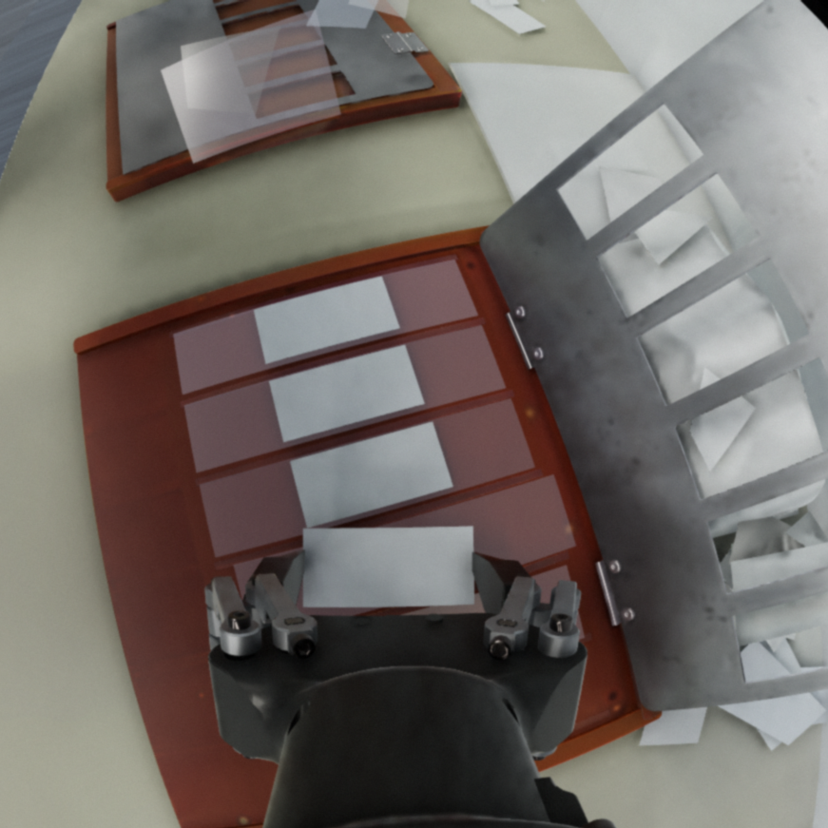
Grasp planning: width of the white strip at 379,552? No need to be exact. Answer: 3 cm.
From the camera, how far is the translucent film at 236,421? No need to be exact. Answer: 27 cm.
Report the longest visible dimension of the white strip at 379,552. No need to be exact. Answer: 7 cm.
